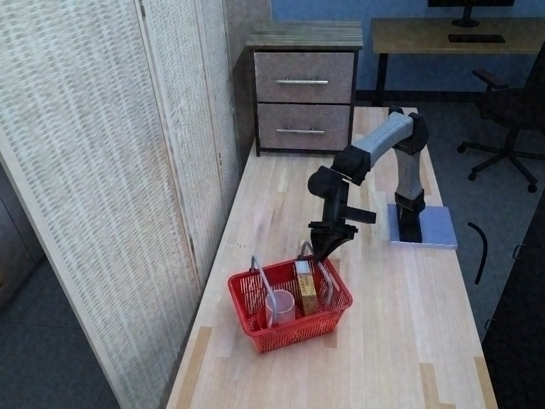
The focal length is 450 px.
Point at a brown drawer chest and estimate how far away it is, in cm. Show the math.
Location: (321, 63)
Opposite edges: (303, 19), (307, 153)
Apparent size = sqrt((307 - 303)**2 + (153 - 19)**2) = 134 px
Real size ~ 53.4 cm
Distance from the camera = focal length * real size / apparent size = 450 * 53.4 / 134 = 179.3 cm
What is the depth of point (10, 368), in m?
2.049
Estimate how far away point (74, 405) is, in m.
1.891
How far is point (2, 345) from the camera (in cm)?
215.0
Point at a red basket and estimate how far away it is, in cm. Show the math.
Location: (281, 275)
Opposite edges: (236, 310), (340, 278)
Apparent size = sqrt((340 - 236)**2 + (310 - 278)**2) = 109 px
Real size ~ 28.2 cm
Distance from the camera = focal length * real size / apparent size = 450 * 28.2 / 109 = 116.4 cm
